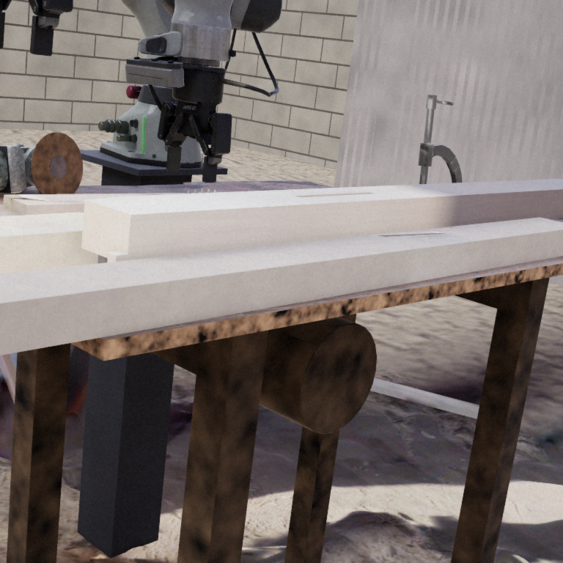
[request] I need the actual distance from the spot at pixel (459, 201) to the metal clamp near (441, 149), not the on-screen one. Use inches.
[reply] about 15 in
[request] depth of the board near (28, 299)
Use inches.
[reply] about 27 in
[request] the camera and the metal clamp near (441, 149) less than 80 in apart?
[reply] yes
[request] The spot at pixel (25, 469) closer than the spot at pixel (83, 299)?
[reply] no
